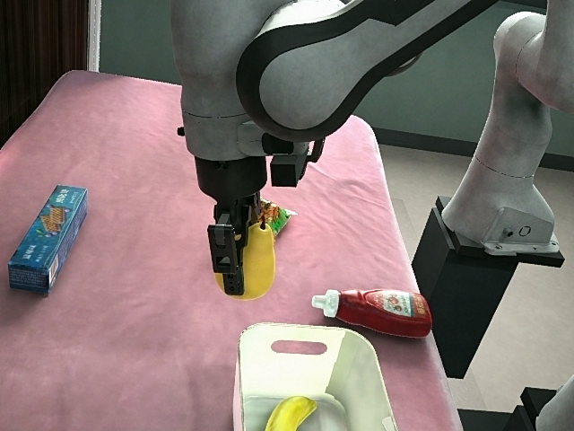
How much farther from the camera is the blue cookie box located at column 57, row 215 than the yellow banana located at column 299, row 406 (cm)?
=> The gap is 20.2 cm.
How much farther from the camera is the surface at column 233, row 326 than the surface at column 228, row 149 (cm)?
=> The gap is 27.0 cm.
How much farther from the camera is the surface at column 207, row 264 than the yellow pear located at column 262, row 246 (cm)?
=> The gap is 29.5 cm.
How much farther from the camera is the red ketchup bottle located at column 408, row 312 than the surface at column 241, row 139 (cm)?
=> The gap is 31.1 cm.
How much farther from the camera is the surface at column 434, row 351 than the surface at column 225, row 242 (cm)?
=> The gap is 27.9 cm.
